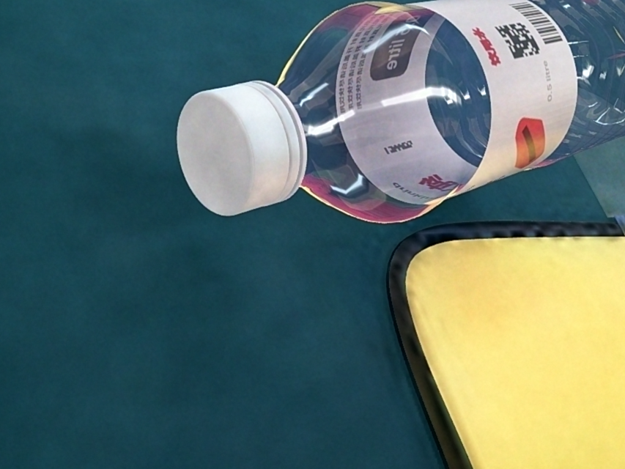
- depth of pixel (9, 286) (millimetres): 193
- viewer distance to pixel (8, 306) (millimetres): 190
- proximity winner pixel (124, 324) vs pixel (579, 216): pixel (124, 324)
- more distant: pixel (286, 119) or pixel (592, 177): pixel (592, 177)
- real distance pixel (124, 324) to pixel (371, 437) (millimetres): 71
